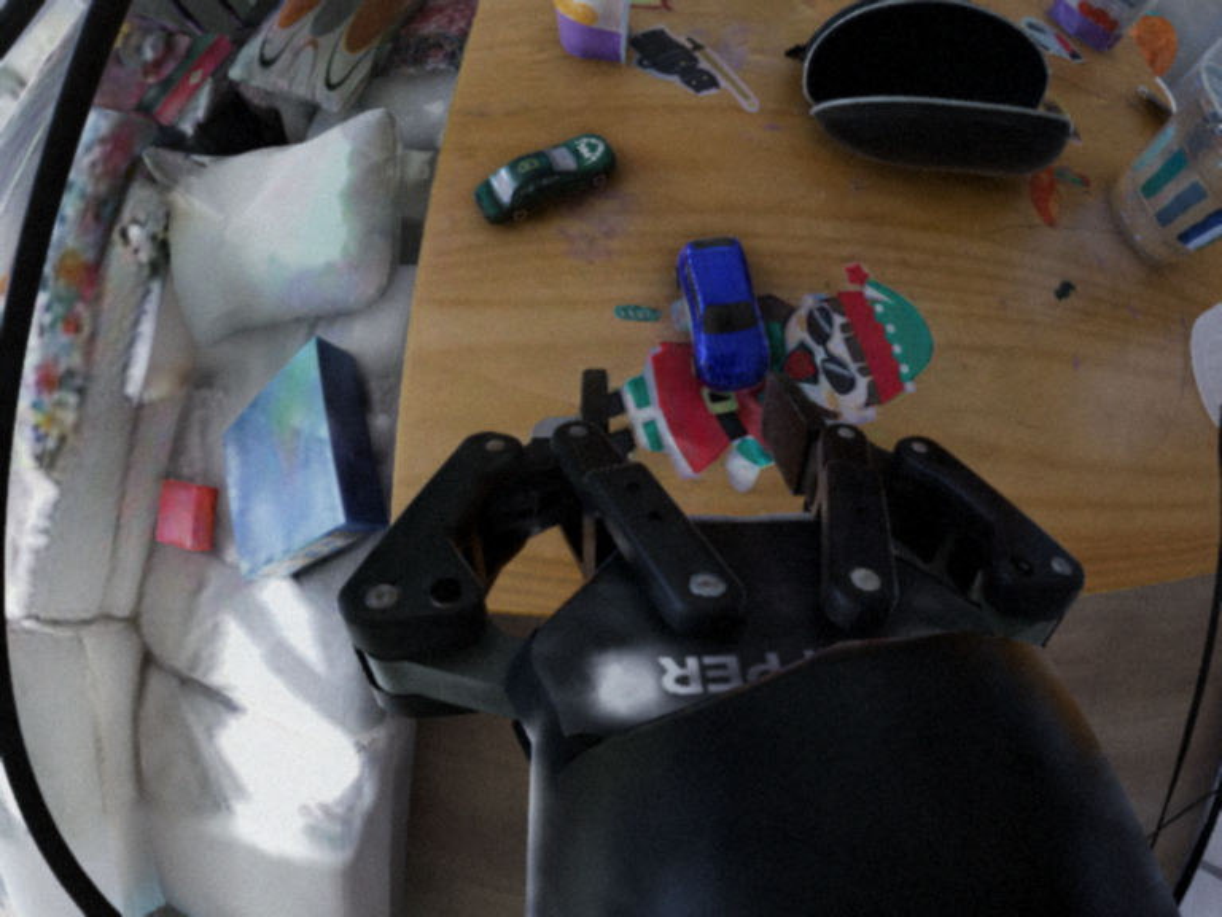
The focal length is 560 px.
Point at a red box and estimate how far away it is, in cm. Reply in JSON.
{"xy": [180, 500], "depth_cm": 81.8}
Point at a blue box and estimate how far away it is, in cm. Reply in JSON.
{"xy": [328, 465], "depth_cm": 72.9}
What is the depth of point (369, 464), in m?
0.831
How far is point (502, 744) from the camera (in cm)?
110.7
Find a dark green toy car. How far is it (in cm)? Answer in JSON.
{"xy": [584, 158], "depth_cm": 24.3}
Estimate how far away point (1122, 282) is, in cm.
22.7
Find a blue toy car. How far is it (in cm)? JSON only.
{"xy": [743, 362], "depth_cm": 21.9}
